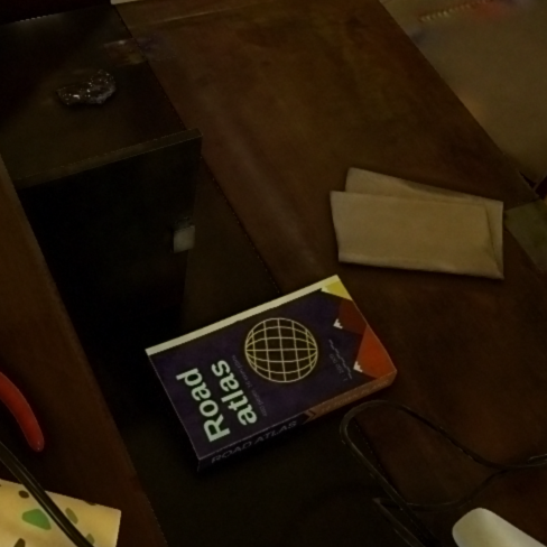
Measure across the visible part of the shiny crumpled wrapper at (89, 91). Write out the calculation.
Real size ~ 6.3 cm
Endpoints: (62, 104), (114, 81)
Apparent size = sqrt((114 - 62)**2 + (104 - 81)**2) = 57 px
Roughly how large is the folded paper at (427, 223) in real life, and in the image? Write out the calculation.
Real size ~ 18.3 cm
Endpoints: (331, 213), (502, 231)
Apparent size = sqrt((502 - 331)**2 + (231 - 213)**2) = 172 px
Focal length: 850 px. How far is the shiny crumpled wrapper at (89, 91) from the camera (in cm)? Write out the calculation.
Distance = focal length * real size / apparent size = 850 * 6.3 / 57 = 93.9 cm
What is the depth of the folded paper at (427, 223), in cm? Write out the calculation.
Distance = focal length * real size / apparent size = 850 * 18.3 / 172 = 90.4 cm
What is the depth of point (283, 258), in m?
0.822
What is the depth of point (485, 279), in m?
0.851
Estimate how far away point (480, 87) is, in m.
1.505
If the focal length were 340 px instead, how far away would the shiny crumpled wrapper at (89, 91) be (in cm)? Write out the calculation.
Distance = focal length * real size / apparent size = 340 * 6.3 / 57 = 37.6 cm
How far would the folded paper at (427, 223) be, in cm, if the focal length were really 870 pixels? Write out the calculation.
Distance = focal length * real size / apparent size = 870 * 18.3 / 172 = 92.6 cm
